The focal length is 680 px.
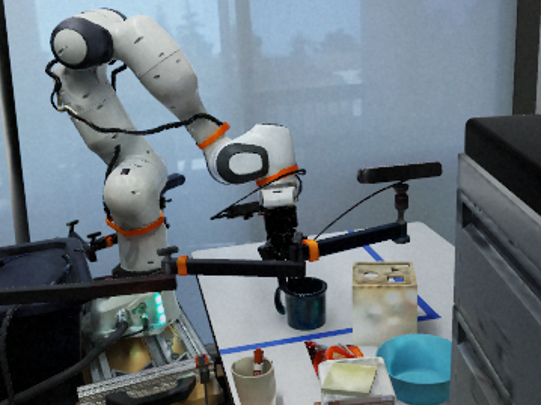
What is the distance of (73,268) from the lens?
1.527 m

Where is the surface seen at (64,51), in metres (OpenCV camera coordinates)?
(-0.400, -0.294, 1.340)

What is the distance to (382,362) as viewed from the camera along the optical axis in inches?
45.61

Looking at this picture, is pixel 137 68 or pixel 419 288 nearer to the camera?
pixel 137 68

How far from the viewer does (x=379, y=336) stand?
147.2cm

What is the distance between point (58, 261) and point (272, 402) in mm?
649

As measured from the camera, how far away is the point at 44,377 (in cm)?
145.4

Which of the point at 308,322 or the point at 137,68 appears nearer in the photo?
the point at 137,68

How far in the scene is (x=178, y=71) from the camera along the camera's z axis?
4.536 ft

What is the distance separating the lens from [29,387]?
1.451 m

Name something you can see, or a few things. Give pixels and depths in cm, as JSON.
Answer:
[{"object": "dark teal mug", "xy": [306, 297], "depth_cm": 153.0}, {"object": "wooden shape sorter box", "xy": [400, 316], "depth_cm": 145.0}, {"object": "beige pitcher", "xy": [253, 404], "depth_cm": 123.4}]

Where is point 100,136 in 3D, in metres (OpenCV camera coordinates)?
(-0.359, -0.141, 1.459)

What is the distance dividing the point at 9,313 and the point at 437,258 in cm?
113.9

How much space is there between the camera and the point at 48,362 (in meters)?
1.445

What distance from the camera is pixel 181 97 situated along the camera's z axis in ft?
4.643

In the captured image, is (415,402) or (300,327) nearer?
(415,402)

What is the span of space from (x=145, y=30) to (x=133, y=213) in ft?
1.235

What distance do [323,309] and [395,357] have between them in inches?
9.79
